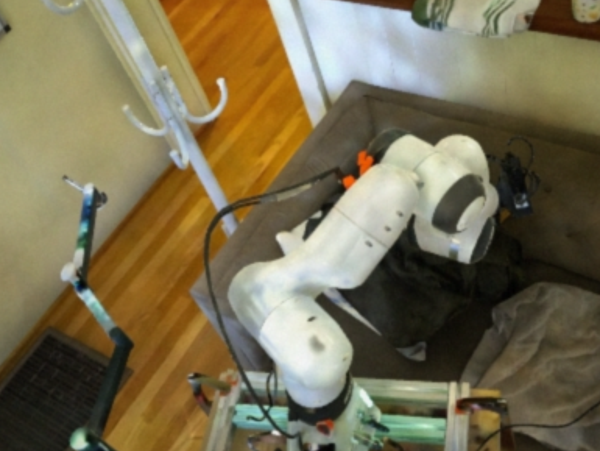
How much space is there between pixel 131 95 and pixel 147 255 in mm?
637

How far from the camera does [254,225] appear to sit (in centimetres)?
187.2

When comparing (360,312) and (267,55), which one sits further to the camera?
(267,55)

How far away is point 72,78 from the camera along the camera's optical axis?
2627mm

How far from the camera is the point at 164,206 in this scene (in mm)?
3011

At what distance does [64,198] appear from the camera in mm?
2750

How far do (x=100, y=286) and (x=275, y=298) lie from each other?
1.880 metres

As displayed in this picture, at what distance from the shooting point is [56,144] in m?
2.651

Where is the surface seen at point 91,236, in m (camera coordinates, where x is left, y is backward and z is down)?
(0.381, -1.318, 0.020)

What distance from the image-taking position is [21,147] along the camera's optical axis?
8.309 ft

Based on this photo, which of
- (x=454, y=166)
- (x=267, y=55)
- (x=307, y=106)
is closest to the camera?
(x=454, y=166)

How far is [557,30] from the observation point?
1512mm

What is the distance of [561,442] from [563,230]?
0.528 metres

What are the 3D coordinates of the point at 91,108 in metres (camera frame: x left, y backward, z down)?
(0.788, -2.732, -0.442)

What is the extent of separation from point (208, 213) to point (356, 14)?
1.252 m

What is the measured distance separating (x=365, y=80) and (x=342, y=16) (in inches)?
8.79

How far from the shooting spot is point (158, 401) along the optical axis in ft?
7.987

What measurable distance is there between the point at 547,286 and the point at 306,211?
24.90 inches

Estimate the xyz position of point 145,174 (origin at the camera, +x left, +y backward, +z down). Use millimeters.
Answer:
(655, -3063, -218)

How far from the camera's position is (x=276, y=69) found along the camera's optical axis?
337.9cm

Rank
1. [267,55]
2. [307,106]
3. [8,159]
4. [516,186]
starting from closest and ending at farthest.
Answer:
[516,186] < [307,106] < [8,159] < [267,55]

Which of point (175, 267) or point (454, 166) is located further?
point (175, 267)
